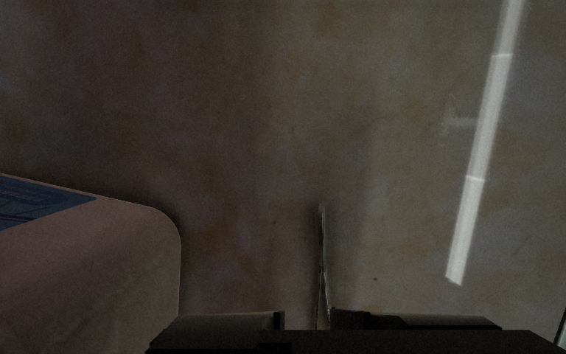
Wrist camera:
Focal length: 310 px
Question: How far is the metal tweezers from the fingertips, broken down into sideways, up-down and forward-back? [cm]
Answer: 0.9 right, then 3.2 up, then 2.5 forward

Question: How big is the sideways gap from the hand to the surface at (236, 44), and which way? [cm]
Answer: 3.3 left

Question: What is the fingertip distance to the surface at (158, 300)? [cm]
Answer: 8.1

Question: Lateral offset, tool tip to the surface at (44, 41)? [cm]
Answer: 14.6 left

Question: What distance along the pointing axis separates the jaws from the surface at (236, 44)? [cm]
Answer: 1.7

Question: what's the forward distance to the surface at (44, 41) from the fingertips along the tool axis
[cm]
Answer: 4.0

Question: Estimate the vertical offset, in the gripper's frame, from the end-effector axis to the surface at (44, 41). [cm]
Answer: 14.3 up

